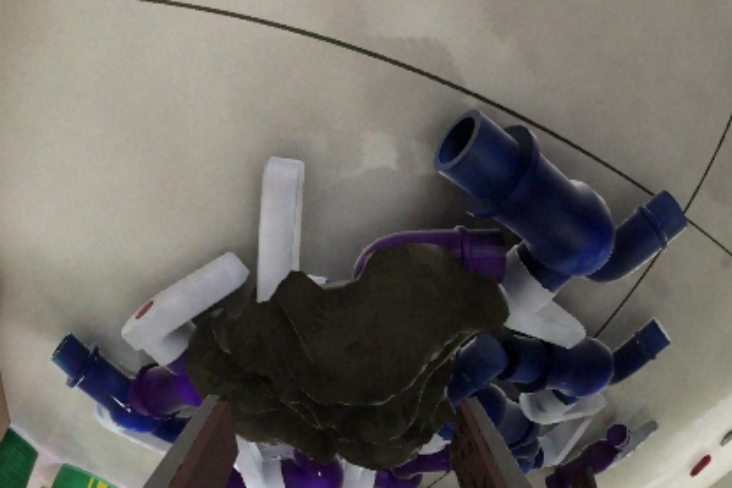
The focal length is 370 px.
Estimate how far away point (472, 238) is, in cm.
9.7
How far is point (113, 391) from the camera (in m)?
0.139
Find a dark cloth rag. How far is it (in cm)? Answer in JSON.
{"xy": [321, 374], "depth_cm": 8.7}
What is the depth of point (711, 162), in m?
0.101
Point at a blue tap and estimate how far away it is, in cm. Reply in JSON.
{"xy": [530, 191], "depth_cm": 8.2}
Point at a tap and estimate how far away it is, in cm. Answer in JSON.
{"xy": [278, 201], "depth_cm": 9.2}
